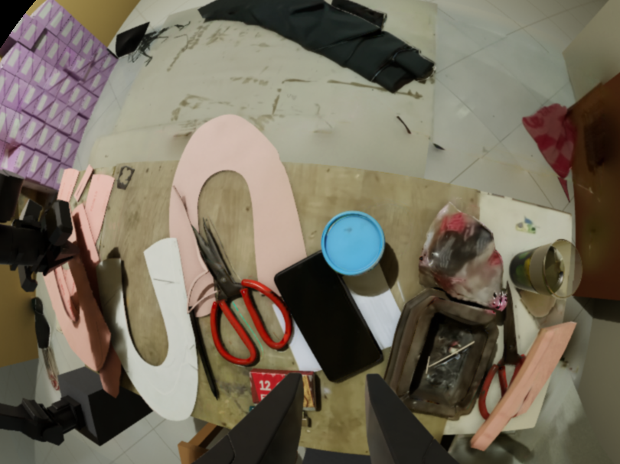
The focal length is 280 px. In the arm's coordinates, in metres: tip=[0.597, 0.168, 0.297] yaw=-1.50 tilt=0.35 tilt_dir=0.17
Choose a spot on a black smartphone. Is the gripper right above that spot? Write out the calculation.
Black smartphone: pixel (319, 300)
Going straight down, the gripper lands at: (349, 302)
Gap right in the picture ≈ -0.037 m
Gap up in the picture ≈ 0.003 m
Picture right, in the arm's axes = (cos(yaw), sin(yaw)) = (cos(-1.50), sin(-1.50)) = (0.071, -0.997)
Picture up, in the arm's axes = (-sin(yaw), cos(yaw)) = (0.997, 0.071)
Move = gap right · picture right + gap up · picture up = -0.037 · (0.071, -0.997) + 0.003 · (0.997, 0.071) = (0.000, 0.037) m
Target = tip + move = (0.597, 0.168) + (0.000, 0.037) = (0.597, 0.205) m
Length of the move = √(0.000² + 0.037²) = 0.037 m
Lined up (within 0.02 m)? 0.037 ≥ 0.02, so no
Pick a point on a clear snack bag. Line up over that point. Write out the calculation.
Clear snack bag: pixel (451, 239)
Going straight down, the gripper lands at: (349, 302)
Gap right in the picture ≈ 0.122 m
Gap up in the picture ≈ 0.075 m
Picture right, in the arm's axes = (cos(yaw), sin(yaw)) = (cos(-1.50), sin(-1.50)) = (0.071, -0.997)
Picture up, in the arm's axes = (-sin(yaw), cos(yaw)) = (0.997, 0.071)
Move = gap right · picture right + gap up · picture up = 0.122 · (0.071, -0.997) + 0.075 · (0.997, 0.071) = (0.083, -0.116) m
Target = tip + move = (0.597, 0.168) + (0.083, -0.116) = (0.680, 0.052) m
Length of the move = √(0.083² + (-0.116)²) = 0.143 m
Already lined up (within 0.02 m)? 0.143 ≥ 0.02, so no
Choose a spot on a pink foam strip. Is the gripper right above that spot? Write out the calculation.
Pink foam strip: pixel (543, 364)
Going straight down, the gripper lands at: (349, 302)
Gap right in the picture ≈ 0.286 m
Gap up in the picture ≈ -0.099 m
Picture right, in the arm's axes = (cos(yaw), sin(yaw)) = (cos(-1.50), sin(-1.50)) = (0.071, -0.997)
Picture up, in the arm's axes = (-sin(yaw), cos(yaw)) = (0.997, 0.071)
Move = gap right · picture right + gap up · picture up = 0.286 · (0.071, -0.997) + (-0.099) · (0.997, 0.071) = (-0.078, -0.292) m
Target = tip + move = (0.597, 0.168) + (-0.078, -0.292) = (0.519, -0.124) m
Length of the move = √((-0.078)² + (-0.292)²) = 0.302 m
Lined up (within 0.02 m)? 0.302 ≥ 0.02, so no
